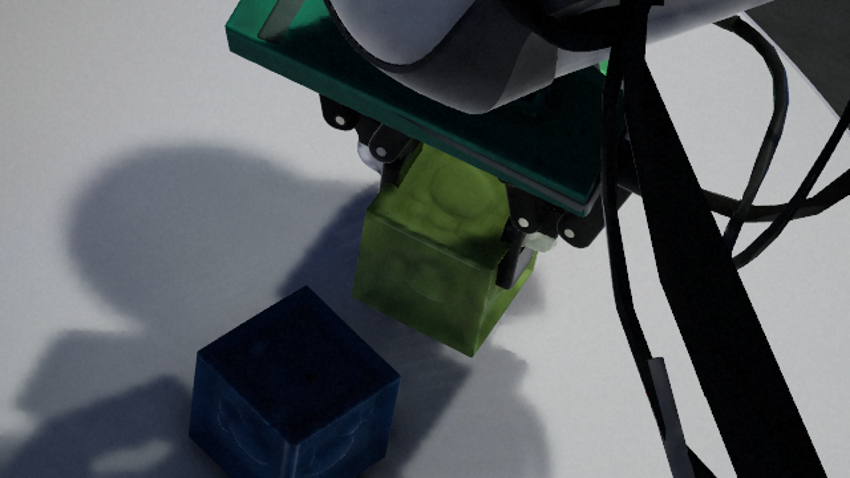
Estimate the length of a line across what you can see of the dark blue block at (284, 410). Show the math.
Physical size ≈ 7.5 cm
Edges: (224, 471), (359, 336)
Apparent size = √((359 − 224)² + (471 − 336)²) = 191 px
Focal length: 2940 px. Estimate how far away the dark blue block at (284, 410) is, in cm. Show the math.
Depth = focal length × physical size / apparent size = 2940 × 7.5 / 191 = 115.4 cm
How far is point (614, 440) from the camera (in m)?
1.157
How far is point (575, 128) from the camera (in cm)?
93.0
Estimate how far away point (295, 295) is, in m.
1.112
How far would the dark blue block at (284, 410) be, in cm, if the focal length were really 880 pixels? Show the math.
Depth = focal length × physical size / apparent size = 880 × 7.5 / 191 = 34.6 cm
